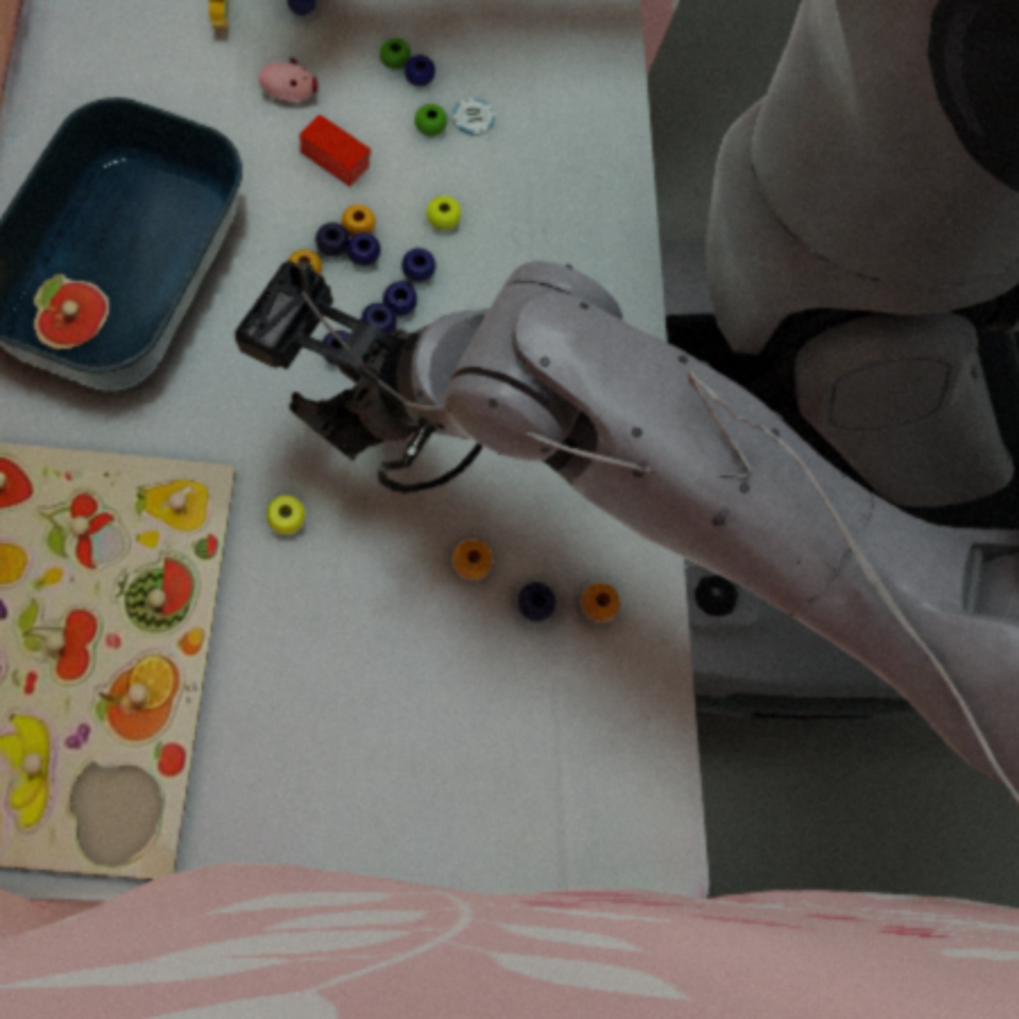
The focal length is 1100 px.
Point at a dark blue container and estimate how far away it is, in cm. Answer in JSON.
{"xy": [132, 207], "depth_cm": 97.8}
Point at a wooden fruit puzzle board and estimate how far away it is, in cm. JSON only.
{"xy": [105, 809], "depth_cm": 77.3}
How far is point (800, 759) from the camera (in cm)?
154.5
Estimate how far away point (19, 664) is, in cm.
80.4
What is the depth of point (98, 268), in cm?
95.0
